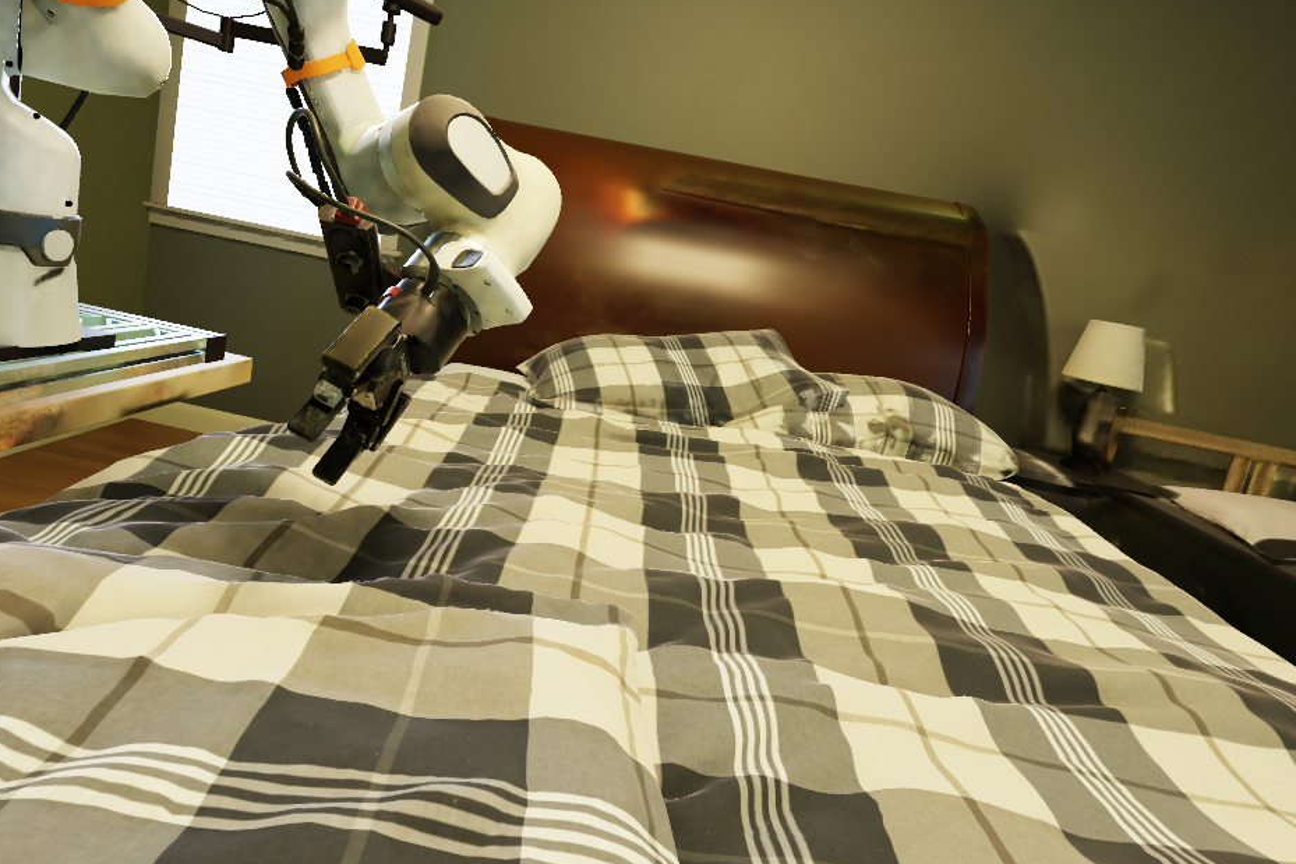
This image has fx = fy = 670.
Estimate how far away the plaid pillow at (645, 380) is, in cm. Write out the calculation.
Actual size ≈ 64.9 cm
Endpoints: (534, 384), (813, 375)
Size in the image = √((813 − 534)² + (384 − 375)²) = 279 px
Distance = focal length × actual size ÷ size in the image = 670 × 64.9 ÷ 279 = 155.9 cm
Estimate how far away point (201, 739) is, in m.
0.347
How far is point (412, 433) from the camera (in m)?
1.102
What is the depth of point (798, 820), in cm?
46.2
